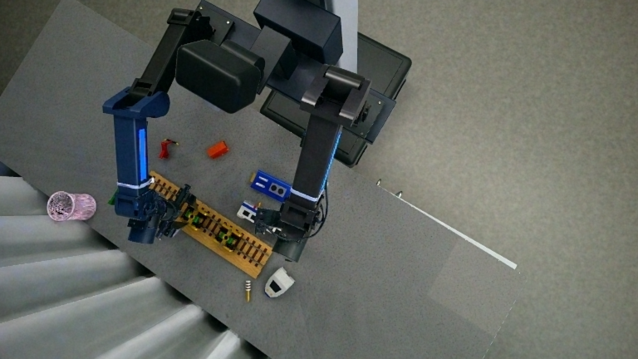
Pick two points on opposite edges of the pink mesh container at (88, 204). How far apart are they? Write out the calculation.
Actual size ≈ 8.2 cm
Edge pixels: (71, 193), (71, 220)
Size in pixels = 220 − 193 = 27 px
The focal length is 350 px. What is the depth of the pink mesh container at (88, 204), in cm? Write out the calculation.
Depth = focal length × actual size / size in pixels = 350 × 8.2 / 27 = 106.3 cm
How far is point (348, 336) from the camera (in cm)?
104.5
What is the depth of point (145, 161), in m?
0.817
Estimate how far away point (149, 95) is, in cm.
80.1
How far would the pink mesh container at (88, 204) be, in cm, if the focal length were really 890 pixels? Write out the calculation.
Depth = focal length × actual size / size in pixels = 890 × 8.2 / 27 = 270.3 cm
